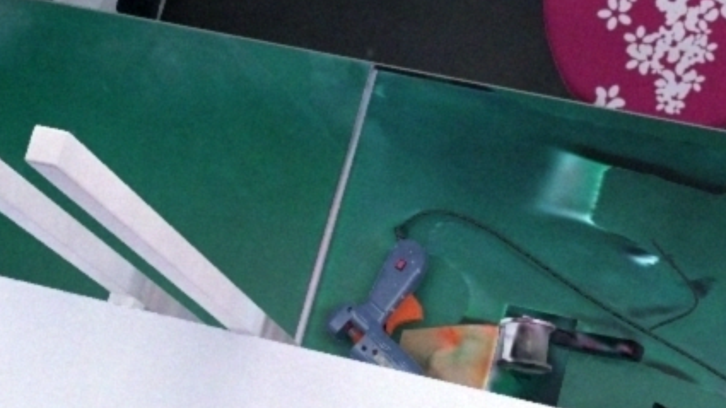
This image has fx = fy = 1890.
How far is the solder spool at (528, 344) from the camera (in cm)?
226.8
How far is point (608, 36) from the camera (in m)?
2.742
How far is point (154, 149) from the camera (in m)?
2.509
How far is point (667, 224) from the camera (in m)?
2.337
